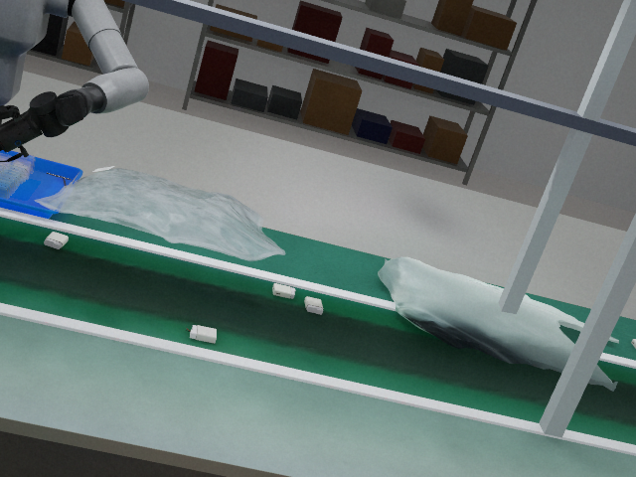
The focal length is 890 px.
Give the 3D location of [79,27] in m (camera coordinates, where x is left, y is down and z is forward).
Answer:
(0.603, -0.534, 2.245)

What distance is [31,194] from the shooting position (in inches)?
87.43

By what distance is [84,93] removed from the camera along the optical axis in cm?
197.2

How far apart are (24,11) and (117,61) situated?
0.927 feet

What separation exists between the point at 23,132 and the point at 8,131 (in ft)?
0.097

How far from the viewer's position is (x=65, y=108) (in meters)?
1.860

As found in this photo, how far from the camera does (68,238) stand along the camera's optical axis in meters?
2.041

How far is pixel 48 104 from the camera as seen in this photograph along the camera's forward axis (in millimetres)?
1852

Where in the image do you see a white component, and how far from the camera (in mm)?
(209, 336), 1816 mm

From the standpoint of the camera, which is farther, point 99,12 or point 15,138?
point 99,12

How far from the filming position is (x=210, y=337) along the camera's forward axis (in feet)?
5.958

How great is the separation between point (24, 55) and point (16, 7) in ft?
0.608

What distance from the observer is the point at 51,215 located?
2116 millimetres

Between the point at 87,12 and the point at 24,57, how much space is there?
266 millimetres

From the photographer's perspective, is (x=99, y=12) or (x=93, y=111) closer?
(x=93, y=111)

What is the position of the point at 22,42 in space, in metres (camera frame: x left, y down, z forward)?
(0.748, -0.497, 2.243)

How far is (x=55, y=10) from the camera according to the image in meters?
2.261

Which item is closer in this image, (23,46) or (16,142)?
(16,142)
